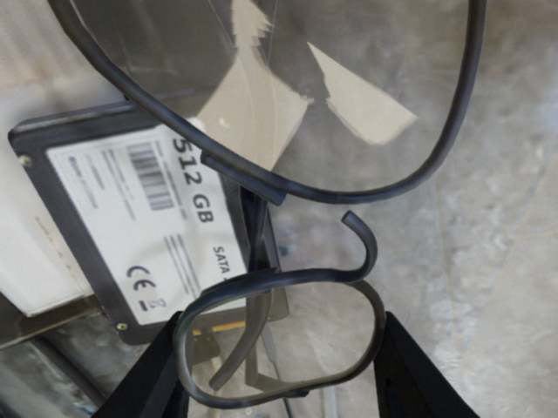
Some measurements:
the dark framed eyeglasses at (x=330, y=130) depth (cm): 6.4
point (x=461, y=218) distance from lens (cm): 12.4
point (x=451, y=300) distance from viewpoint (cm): 14.4
